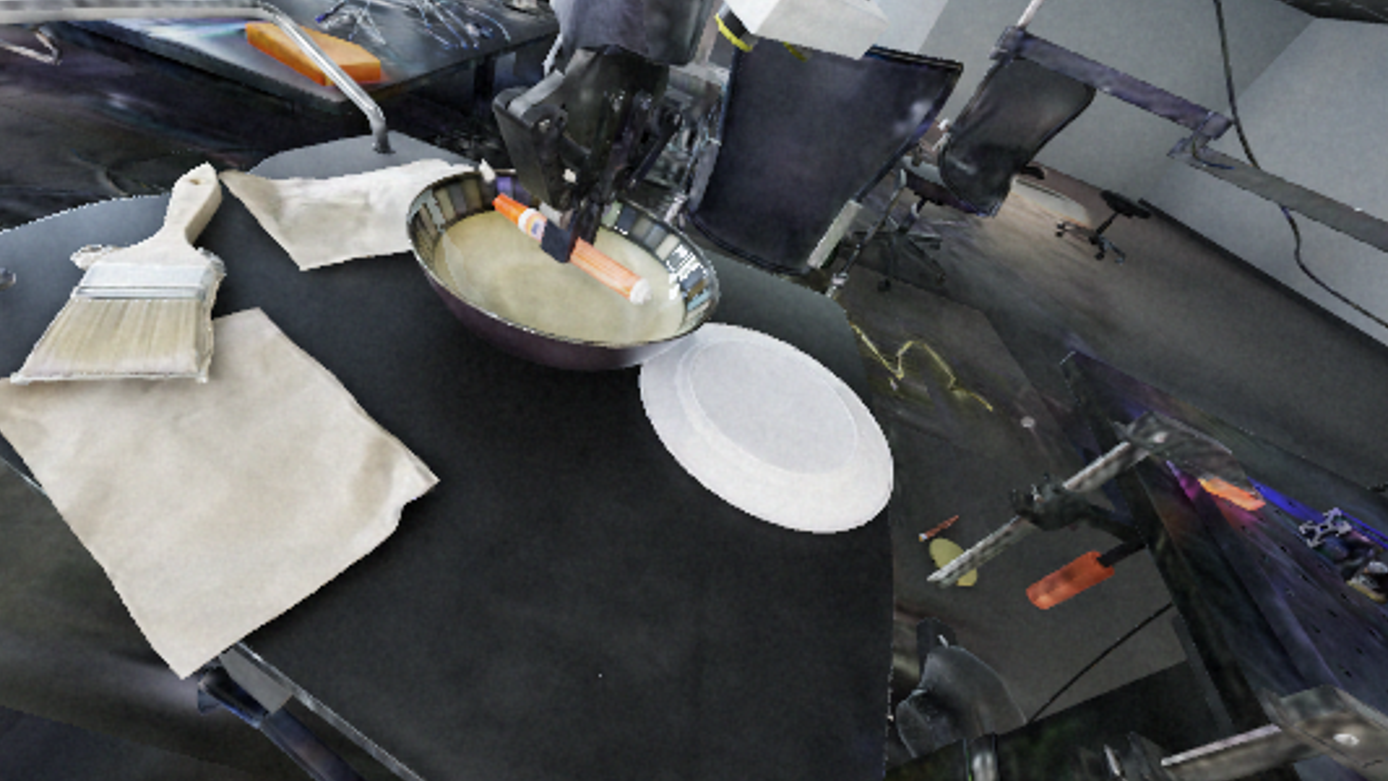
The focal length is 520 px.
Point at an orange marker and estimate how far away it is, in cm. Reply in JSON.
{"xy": [631, 290], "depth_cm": 31.4}
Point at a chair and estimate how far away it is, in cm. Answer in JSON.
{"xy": [787, 123], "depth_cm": 119.1}
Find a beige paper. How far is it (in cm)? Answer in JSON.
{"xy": [355, 209], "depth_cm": 39.2}
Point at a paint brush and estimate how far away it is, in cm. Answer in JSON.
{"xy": [115, 329], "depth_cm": 24.3}
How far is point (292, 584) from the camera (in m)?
0.198
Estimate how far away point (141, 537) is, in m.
0.195
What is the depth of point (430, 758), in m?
0.178
